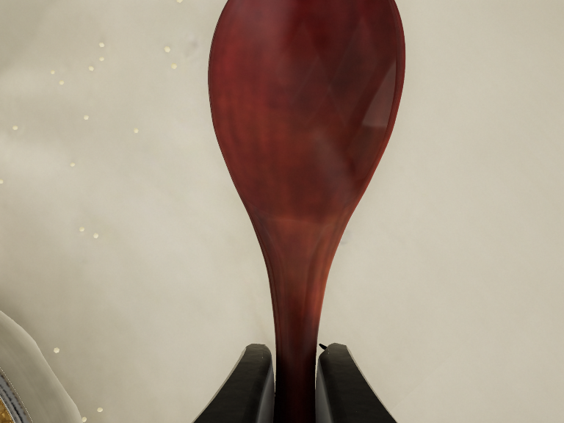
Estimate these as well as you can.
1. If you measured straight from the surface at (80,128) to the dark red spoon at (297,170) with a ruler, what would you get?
0.089 metres
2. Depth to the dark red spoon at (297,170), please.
0.126 metres
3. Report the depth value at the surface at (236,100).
0.126 metres
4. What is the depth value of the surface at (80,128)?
0.181 metres
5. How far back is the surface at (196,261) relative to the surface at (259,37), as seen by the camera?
0.050 metres
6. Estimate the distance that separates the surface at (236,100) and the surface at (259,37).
0.015 metres
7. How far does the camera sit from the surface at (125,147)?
0.180 metres
